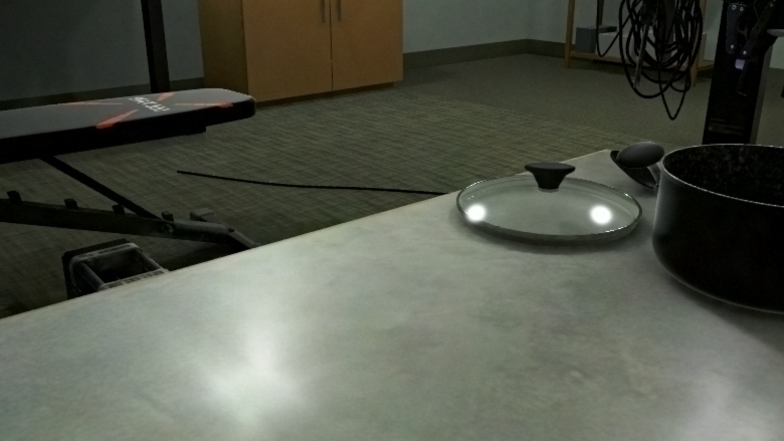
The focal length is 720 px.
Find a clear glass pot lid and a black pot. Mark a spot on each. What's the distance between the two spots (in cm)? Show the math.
Clear glass pot lid: pixel (533, 214), depth ≈ 85.4 cm
Black pot: pixel (759, 234), depth ≈ 64.8 cm
Gap across the image ≈ 17.2 cm
Depth gap = 85.4 − 64.8 = 20.6 cm
Straight-line distance = √(gap across the image² + depth gap²) = √(17.2² + 20.6²) = 26.8 cm
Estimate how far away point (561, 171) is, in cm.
89.9
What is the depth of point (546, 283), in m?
0.738
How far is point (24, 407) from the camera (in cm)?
53.3
